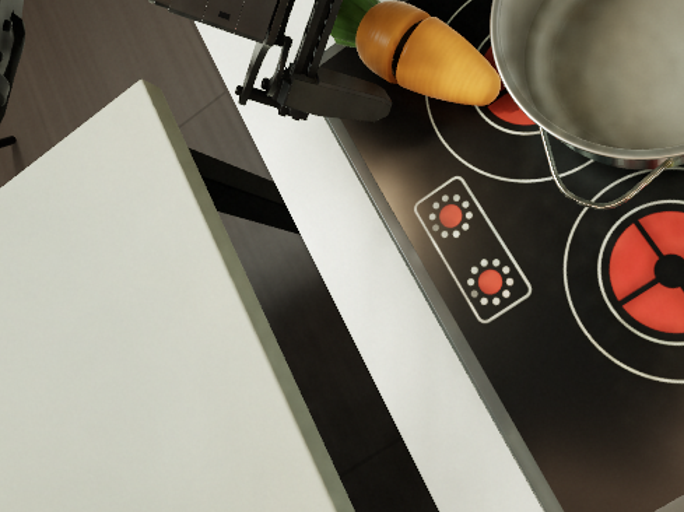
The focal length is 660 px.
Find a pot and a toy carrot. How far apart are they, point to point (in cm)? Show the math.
Pot: pixel (645, 21), depth ≈ 30.6 cm
Toy carrot: pixel (446, 74), depth ≈ 30.1 cm
Offset in the image plane ≈ 9.5 cm
Depth offset = 30.6 − 30.1 = 0.5 cm
Straight-line distance = √(offset in the image plane² + depth offset²) = √(9.5² + 0.5²) = 9.5 cm
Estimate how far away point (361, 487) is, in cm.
86.2
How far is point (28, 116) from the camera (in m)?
1.201
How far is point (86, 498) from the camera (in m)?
0.482
